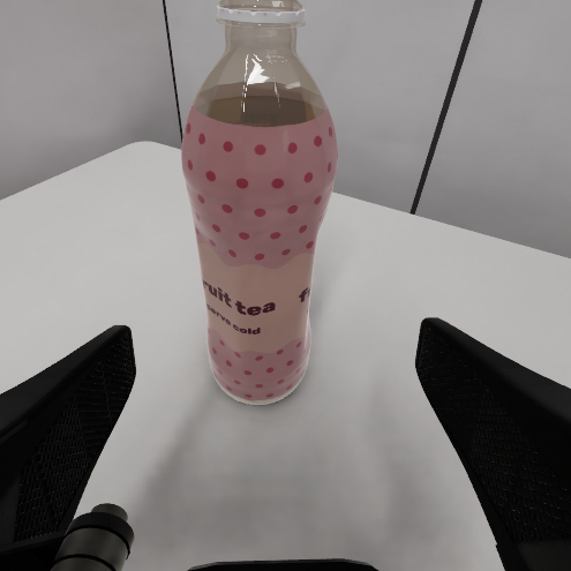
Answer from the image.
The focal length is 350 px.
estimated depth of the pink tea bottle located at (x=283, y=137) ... 11 cm
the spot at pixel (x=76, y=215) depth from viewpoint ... 36 cm
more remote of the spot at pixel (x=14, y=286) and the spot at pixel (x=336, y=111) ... The spot at pixel (x=336, y=111)
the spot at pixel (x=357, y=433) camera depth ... 23 cm
